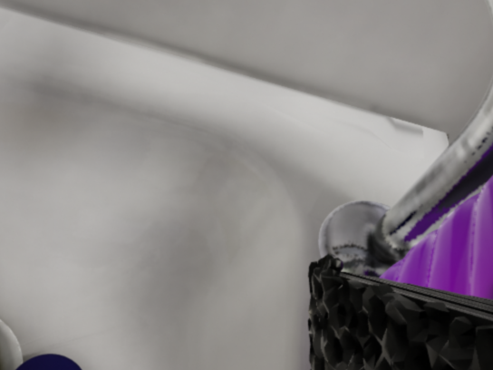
Looking down the gripper's axis, the fingertips are behind the point at (428,261) by 2.7 inches.
In the left-right direction, the point at (428,261) is displaced from the claw by 3.2 inches right.
Lining my fingers up with the point at (199,307) takes a sideways move of 0.7 inches right.
Along the tool axis, the point at (199,307) sits beyond the tool tip by 7.4 inches.
